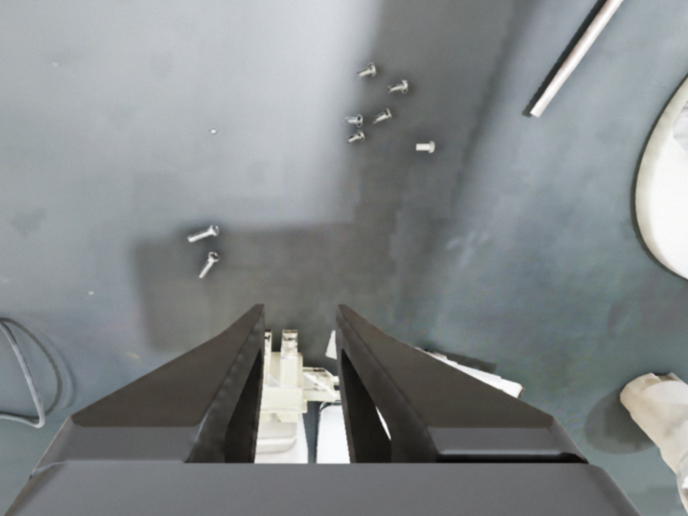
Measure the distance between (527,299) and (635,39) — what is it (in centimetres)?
12.7

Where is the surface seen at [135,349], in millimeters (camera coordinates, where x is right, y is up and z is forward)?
(-125, -54, 219)

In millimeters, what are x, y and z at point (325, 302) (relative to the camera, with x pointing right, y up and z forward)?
(-12, -24, 217)

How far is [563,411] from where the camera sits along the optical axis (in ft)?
0.885

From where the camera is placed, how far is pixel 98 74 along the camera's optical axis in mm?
153

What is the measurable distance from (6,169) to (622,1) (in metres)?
0.280

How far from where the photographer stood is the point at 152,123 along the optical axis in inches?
6.48

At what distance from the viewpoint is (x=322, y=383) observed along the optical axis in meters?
0.222

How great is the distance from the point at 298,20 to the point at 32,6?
4.34 inches

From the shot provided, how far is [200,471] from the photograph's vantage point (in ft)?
0.146

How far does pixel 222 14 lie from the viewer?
15.0 centimetres

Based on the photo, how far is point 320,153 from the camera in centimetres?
18.0

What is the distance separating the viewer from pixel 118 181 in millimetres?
174

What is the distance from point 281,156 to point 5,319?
186 mm

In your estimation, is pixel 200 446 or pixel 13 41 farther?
pixel 13 41

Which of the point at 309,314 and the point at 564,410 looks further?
the point at 564,410

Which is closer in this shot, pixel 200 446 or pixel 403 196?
pixel 200 446
